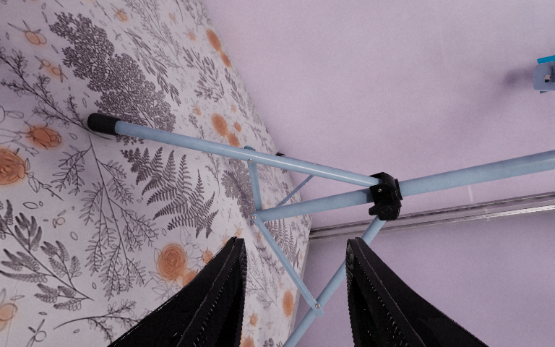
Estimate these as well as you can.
1. Which is farther away in this picture, the light blue music stand at [382, 187] or the surface at [474, 226]?
The surface at [474, 226]
2. Which is closer to the camera if you compare the surface at [269, 56] and the surface at [138, 279]?
The surface at [138, 279]
3. So how far away from us is the surface at [234, 38] in this picture, in m?
0.507 m
4. Depth estimate for the surface at [311, 279], please. Answer in m.
0.646 m
5. What's the depth of the surface at [259, 24] in this frame, in m?
0.481 m
6. How far does the surface at [57, 235] lie from the point of view of this shot, in m?
0.210 m
7. If you measured straight from the surface at [269, 56] to the light blue music stand at [382, 187] with a ruler, what would you get, in m?
0.359 m
